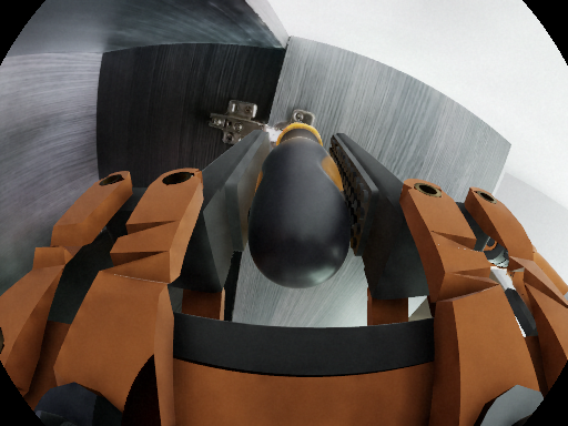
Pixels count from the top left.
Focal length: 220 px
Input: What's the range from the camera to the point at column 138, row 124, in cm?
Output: 23.4 cm
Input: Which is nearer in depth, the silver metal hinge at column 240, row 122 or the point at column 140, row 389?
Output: The point at column 140, row 389
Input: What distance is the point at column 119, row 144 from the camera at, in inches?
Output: 10.0 in
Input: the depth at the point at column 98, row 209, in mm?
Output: 29 mm
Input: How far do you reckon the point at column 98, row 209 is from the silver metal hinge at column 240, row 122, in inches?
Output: 7.5 in
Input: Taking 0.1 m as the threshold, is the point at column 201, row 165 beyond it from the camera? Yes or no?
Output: Yes
